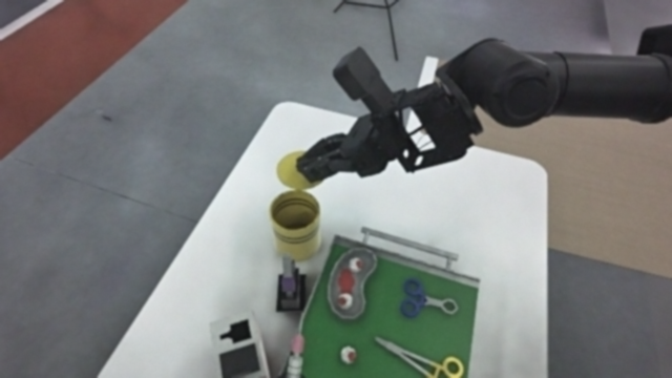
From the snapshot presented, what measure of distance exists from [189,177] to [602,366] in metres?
1.79

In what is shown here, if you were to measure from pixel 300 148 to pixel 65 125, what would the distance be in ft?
5.84

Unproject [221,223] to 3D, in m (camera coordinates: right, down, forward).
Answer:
(-0.219, 0.065, 0.758)

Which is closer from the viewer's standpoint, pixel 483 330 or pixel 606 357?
pixel 483 330

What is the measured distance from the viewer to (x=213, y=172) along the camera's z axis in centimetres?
187.3

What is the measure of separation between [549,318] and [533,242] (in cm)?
90.5

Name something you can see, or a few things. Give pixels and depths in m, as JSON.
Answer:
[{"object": "dish", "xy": [340, 269], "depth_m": 0.624}, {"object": "syringe", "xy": [293, 364], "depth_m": 0.452}, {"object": "tub", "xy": [294, 216], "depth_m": 0.738}, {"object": "needle holder", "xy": [401, 352], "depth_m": 0.547}]

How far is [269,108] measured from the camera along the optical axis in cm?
215.9

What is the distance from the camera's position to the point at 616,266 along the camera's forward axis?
5.251 ft

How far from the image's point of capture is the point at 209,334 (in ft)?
2.06

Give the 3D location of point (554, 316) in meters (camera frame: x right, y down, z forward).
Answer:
(0.809, 0.472, 1.469)

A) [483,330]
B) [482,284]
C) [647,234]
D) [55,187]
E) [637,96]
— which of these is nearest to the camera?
[637,96]

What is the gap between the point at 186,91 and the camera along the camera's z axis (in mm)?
2236

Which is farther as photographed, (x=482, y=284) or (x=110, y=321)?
(x=110, y=321)

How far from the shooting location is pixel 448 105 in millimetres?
473

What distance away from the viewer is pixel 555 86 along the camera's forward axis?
0.42 metres

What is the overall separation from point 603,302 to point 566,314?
16.3 cm

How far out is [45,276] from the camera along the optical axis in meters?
1.54
